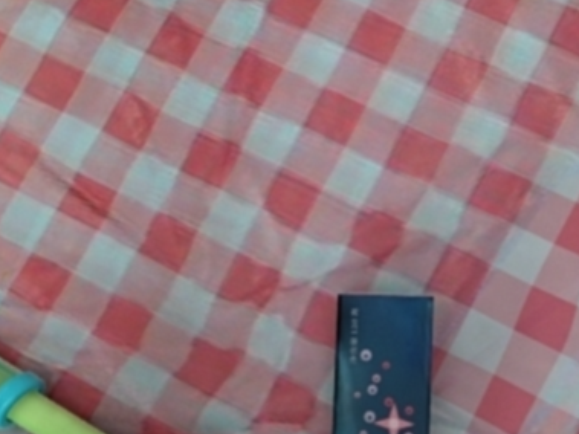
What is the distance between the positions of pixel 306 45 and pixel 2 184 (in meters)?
0.22

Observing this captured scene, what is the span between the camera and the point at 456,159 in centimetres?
27.1

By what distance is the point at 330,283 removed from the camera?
278 millimetres

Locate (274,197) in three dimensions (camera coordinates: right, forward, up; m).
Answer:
(-0.005, 0.293, 0.012)

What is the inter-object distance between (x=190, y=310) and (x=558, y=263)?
0.779ft

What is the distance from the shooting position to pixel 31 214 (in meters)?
0.33

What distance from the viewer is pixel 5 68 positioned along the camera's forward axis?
0.34 metres

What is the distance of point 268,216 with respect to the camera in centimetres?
29.2

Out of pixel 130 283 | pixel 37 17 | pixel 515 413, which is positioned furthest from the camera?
pixel 37 17

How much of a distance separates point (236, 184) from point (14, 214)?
0.15 meters

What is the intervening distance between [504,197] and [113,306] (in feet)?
0.86

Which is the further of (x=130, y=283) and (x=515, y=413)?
(x=130, y=283)

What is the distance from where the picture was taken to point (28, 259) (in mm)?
323

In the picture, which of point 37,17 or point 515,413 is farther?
point 37,17

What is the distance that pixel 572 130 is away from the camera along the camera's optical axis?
0.843 feet

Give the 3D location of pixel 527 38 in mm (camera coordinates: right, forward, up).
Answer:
(164, 272, 122)

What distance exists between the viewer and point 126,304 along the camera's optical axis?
305 millimetres
